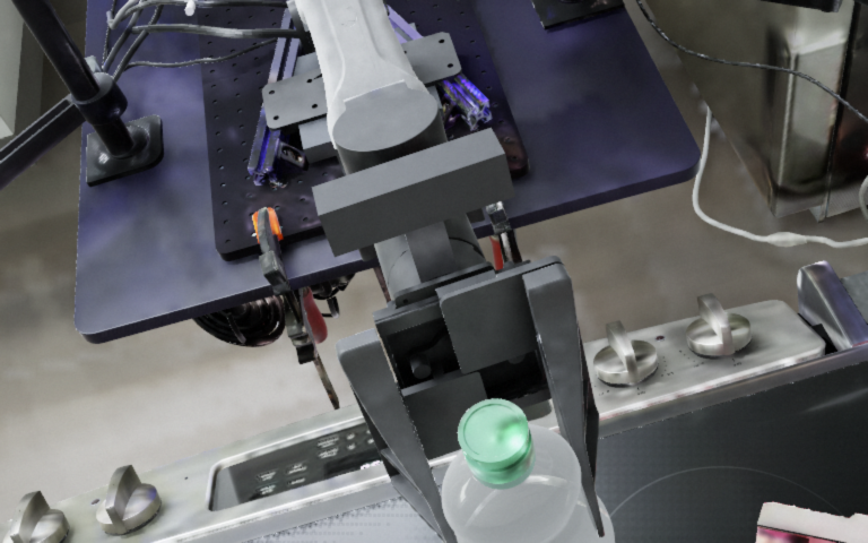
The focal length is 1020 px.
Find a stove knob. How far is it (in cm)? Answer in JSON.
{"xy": [628, 353], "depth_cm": 79.2}
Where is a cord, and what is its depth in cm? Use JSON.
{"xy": [136, 17], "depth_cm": 116.6}
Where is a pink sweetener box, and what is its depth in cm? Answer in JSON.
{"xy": [808, 525], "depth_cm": 54.3}
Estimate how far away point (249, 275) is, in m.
0.94
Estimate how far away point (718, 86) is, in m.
2.05
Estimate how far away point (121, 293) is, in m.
0.96
